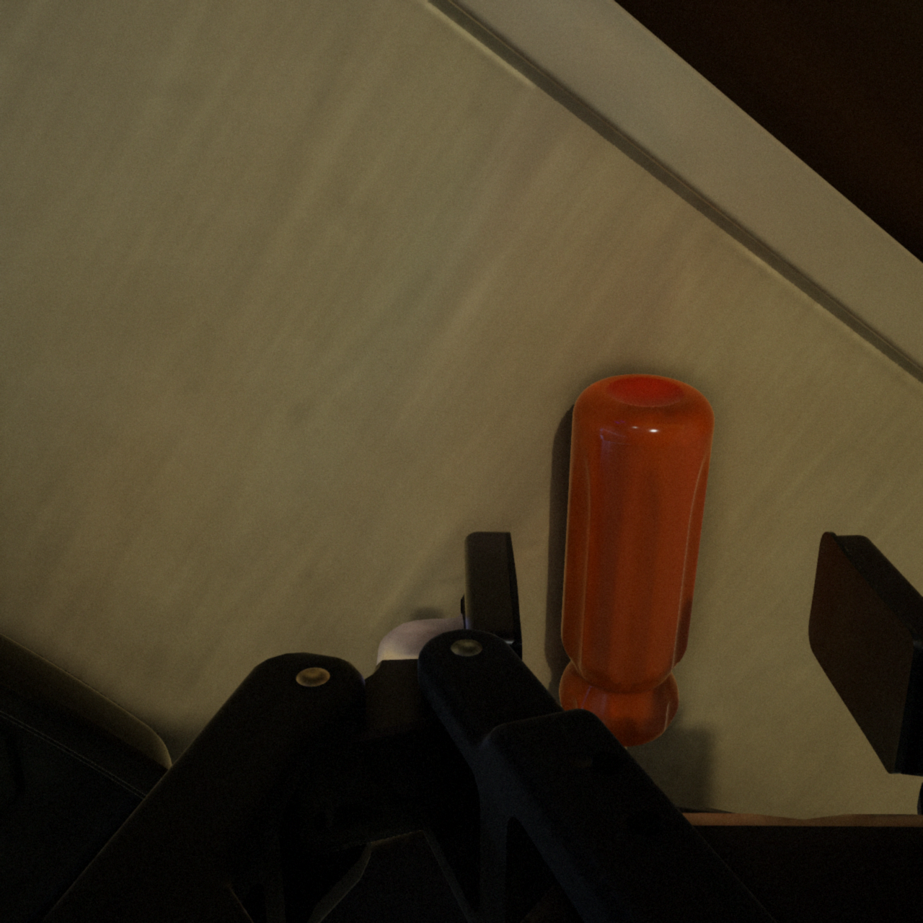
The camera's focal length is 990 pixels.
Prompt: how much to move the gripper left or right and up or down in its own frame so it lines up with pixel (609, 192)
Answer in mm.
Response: left by 4 and up by 59

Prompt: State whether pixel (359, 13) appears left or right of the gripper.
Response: left

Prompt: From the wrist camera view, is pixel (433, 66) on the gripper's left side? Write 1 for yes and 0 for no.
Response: 1

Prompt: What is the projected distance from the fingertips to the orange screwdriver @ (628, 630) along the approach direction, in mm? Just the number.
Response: 39

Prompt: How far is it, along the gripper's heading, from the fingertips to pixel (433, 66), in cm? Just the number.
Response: 4.7

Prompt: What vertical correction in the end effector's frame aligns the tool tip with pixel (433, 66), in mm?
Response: up by 83

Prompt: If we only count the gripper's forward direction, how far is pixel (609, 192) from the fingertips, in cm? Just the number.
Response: 5.6

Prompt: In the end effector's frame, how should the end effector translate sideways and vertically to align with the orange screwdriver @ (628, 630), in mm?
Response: right by 3 and down by 33

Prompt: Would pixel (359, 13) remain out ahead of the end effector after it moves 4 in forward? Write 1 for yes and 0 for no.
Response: 0

